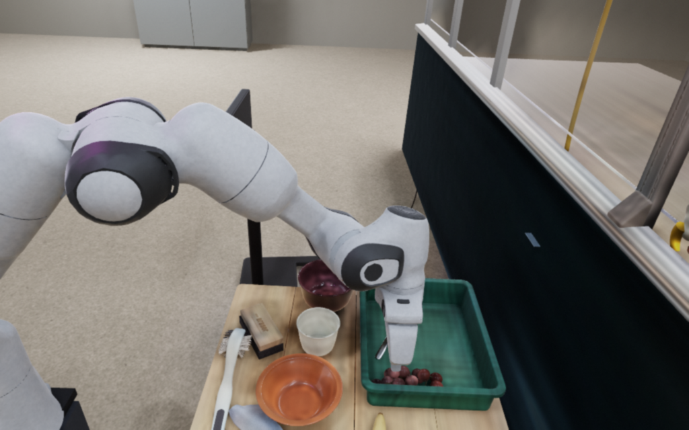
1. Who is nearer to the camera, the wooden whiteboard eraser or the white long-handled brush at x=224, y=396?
The white long-handled brush.
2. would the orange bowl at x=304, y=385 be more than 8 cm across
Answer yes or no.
Yes.
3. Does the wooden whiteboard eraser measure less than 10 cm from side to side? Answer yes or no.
Yes.
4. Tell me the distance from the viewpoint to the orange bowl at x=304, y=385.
94.5 cm.
